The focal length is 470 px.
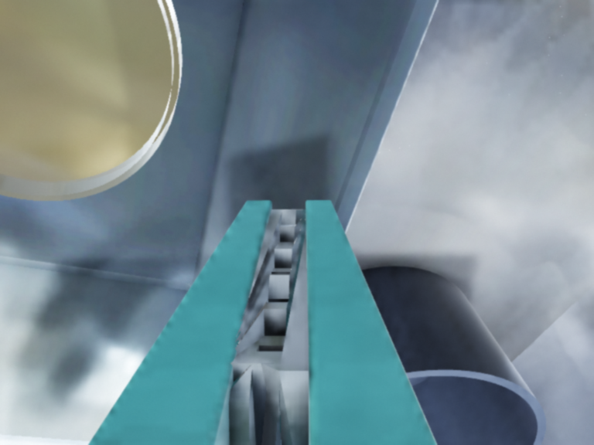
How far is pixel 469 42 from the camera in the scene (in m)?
0.141

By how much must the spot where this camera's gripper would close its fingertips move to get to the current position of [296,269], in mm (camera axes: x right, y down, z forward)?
(1, -3, -26)

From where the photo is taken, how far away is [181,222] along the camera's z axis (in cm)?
16.9

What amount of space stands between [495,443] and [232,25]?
0.187 m

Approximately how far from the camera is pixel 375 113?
0.306ft

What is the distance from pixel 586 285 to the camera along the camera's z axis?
19.4 centimetres

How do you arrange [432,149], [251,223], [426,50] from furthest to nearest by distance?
[432,149] > [426,50] > [251,223]

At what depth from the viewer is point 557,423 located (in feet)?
0.661

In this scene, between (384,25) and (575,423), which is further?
(575,423)

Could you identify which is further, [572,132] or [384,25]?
[572,132]

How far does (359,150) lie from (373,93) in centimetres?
1.2

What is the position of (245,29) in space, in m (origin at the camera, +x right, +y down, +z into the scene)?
(-0.014, -0.054, 0.131)

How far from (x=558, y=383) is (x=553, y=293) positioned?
4.0cm

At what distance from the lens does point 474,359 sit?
0.489 ft

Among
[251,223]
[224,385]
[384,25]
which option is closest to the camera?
[224,385]

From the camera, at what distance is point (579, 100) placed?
0.507 feet

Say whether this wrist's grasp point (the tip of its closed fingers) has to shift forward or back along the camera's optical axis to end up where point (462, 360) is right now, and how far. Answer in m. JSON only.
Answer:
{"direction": "forward", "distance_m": 0.070}

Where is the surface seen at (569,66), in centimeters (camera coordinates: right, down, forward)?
(8.7, -5.0, 14.8)

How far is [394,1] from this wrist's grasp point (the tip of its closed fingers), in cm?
5.3

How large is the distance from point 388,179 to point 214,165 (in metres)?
0.062

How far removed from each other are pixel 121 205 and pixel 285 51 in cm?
8.4

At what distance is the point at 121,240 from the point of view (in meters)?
0.172

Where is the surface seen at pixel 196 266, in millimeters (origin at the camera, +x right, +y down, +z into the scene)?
(-39, 17, 181)

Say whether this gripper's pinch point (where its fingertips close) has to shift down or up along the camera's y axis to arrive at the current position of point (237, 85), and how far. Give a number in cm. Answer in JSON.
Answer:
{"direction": "up", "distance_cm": 4.9}

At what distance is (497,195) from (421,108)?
49 millimetres

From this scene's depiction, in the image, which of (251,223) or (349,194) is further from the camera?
(349,194)

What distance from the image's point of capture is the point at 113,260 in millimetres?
178
